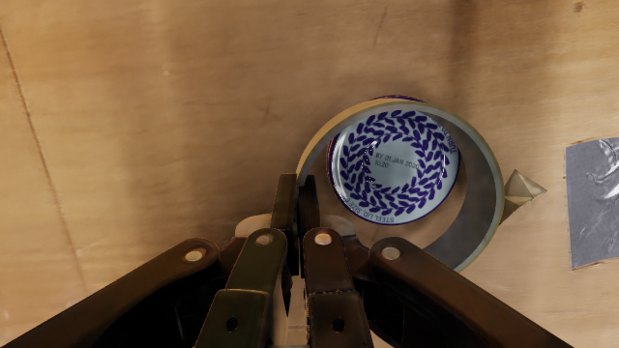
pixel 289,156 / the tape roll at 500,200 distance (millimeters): 96
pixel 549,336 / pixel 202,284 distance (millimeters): 79
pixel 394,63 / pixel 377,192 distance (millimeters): 64
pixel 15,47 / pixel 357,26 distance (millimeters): 164
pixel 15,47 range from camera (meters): 0.149
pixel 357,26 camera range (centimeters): 14.5
